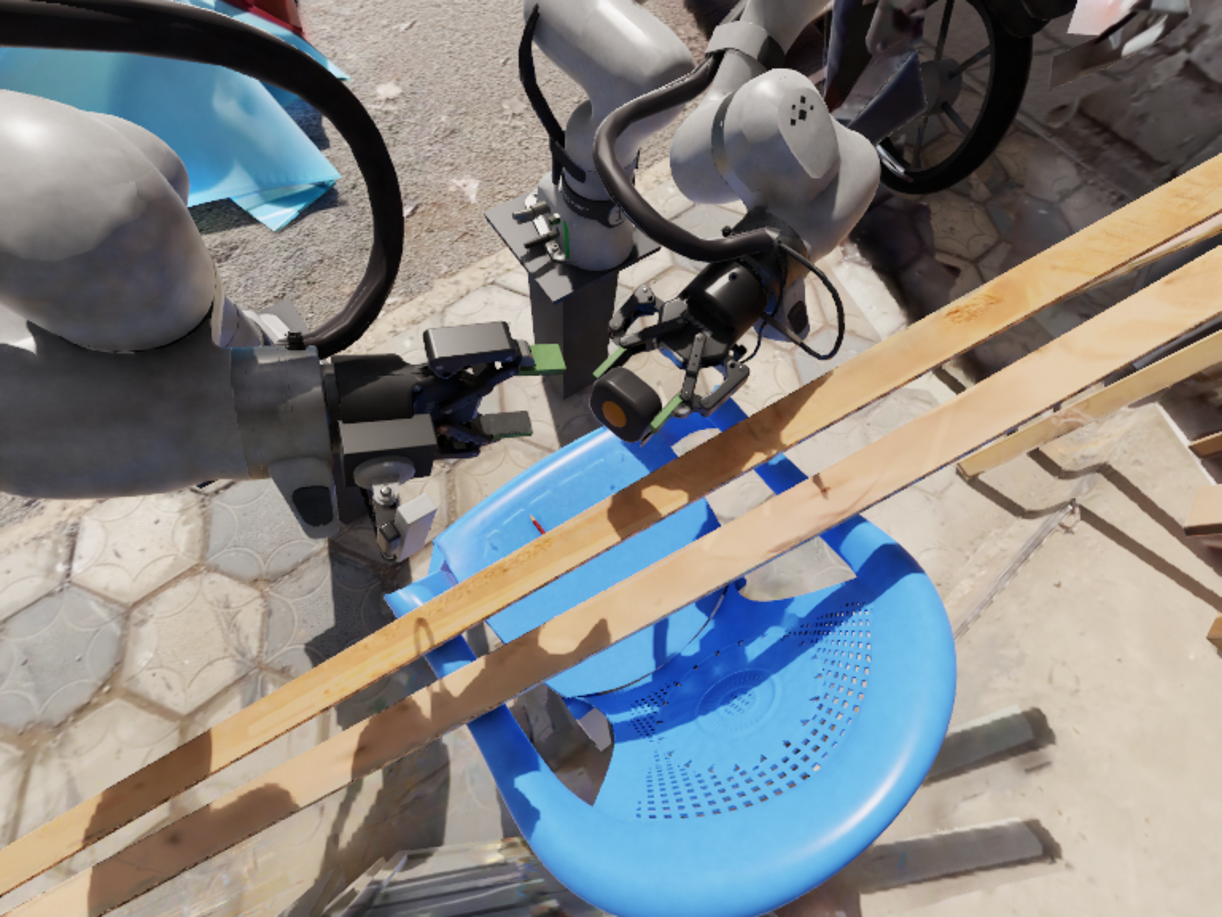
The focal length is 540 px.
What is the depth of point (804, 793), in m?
0.461
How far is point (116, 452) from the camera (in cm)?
29.5
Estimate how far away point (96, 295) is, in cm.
24.1
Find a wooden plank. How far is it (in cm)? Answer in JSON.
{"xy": [1120, 327], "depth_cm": 50.8}
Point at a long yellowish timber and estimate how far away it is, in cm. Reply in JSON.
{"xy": [1211, 355], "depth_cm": 105.5}
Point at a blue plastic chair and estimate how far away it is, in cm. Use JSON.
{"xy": [723, 720], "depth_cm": 62.4}
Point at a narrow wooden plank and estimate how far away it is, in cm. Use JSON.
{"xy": [1031, 277], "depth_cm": 59.1}
